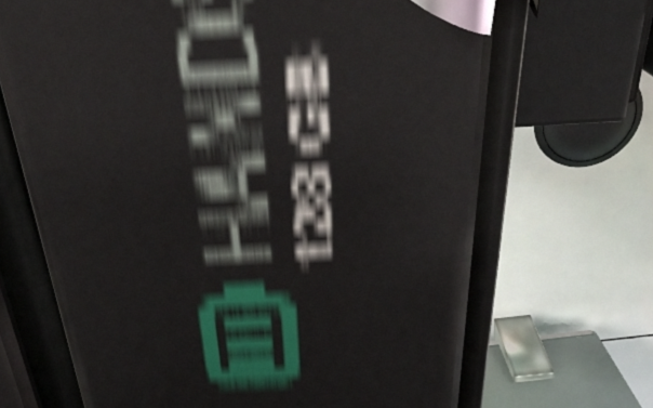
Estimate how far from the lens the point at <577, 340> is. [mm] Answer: I'd say 582mm.
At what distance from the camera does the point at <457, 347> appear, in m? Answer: That's 0.066m.
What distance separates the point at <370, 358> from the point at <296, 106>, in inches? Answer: Somewhere around 1.0in.
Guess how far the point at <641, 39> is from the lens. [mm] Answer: About 168mm.
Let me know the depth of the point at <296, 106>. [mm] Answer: The depth is 55mm.
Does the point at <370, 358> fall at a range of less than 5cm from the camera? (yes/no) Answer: no
